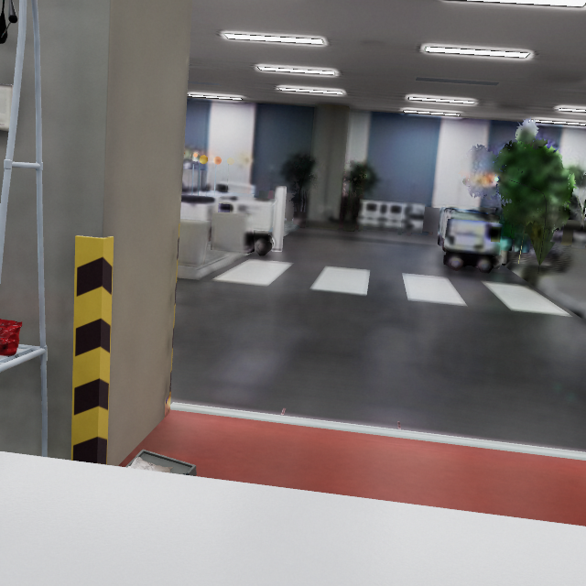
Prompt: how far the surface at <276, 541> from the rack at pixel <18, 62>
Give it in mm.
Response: 1653

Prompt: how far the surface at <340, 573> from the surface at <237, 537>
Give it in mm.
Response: 71

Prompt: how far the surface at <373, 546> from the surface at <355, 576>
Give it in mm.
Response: 38

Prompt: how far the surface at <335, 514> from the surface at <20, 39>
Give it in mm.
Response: 1657

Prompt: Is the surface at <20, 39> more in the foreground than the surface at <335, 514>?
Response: No

